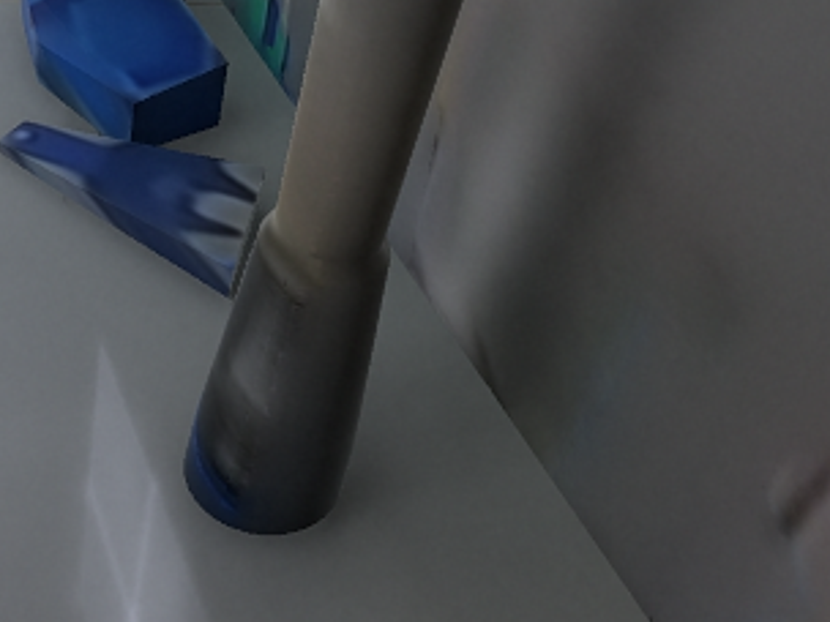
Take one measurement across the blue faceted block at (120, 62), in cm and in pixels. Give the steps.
Real size ~ 8.8 cm
Edges: (30, 56), (226, 69)
Apparent size = sqrt((226 - 30)**2 + (69 - 56)**2) = 196 px
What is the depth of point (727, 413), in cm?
27.1
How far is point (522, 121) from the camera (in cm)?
33.2
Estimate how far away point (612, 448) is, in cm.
31.5
